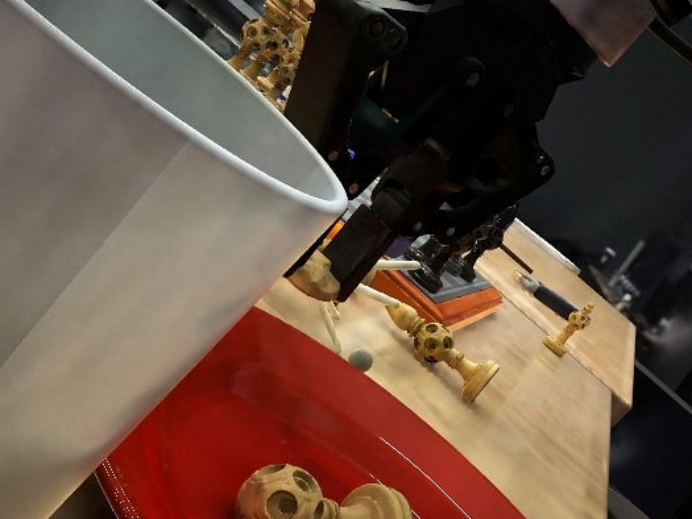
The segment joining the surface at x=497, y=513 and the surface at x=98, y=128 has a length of 33.8 cm.
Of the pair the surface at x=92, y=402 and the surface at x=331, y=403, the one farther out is the surface at x=331, y=403.
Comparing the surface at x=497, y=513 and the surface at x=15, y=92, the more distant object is the surface at x=497, y=513.
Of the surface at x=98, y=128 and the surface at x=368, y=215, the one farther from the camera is the surface at x=368, y=215.
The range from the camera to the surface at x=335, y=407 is 42.5 cm.
